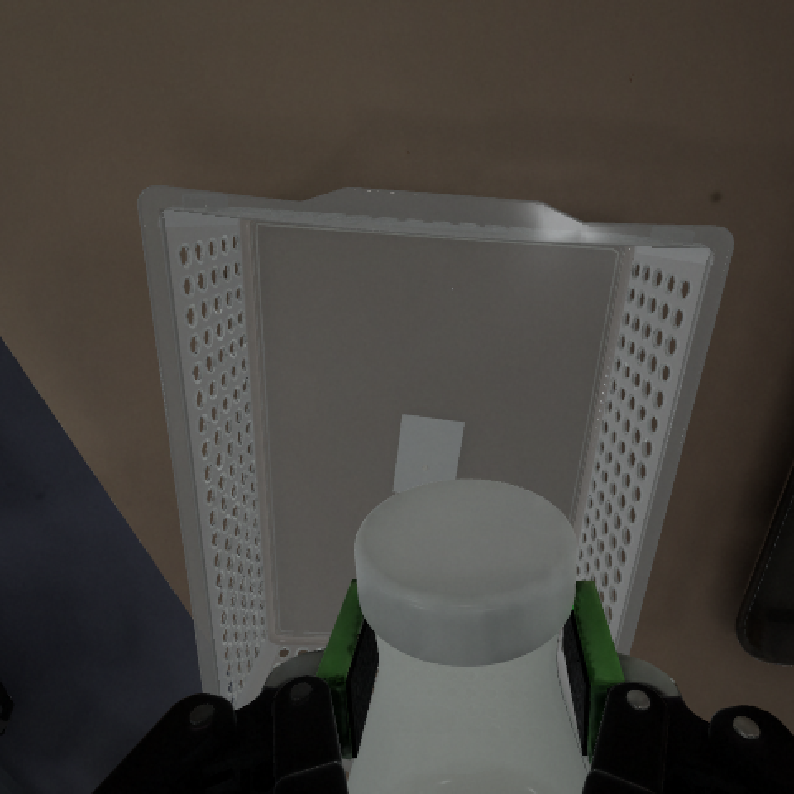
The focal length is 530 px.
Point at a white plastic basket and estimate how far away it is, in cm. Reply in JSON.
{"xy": [528, 323], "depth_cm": 27.6}
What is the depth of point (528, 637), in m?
0.109
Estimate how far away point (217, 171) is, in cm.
24.9
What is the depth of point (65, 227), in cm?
25.6
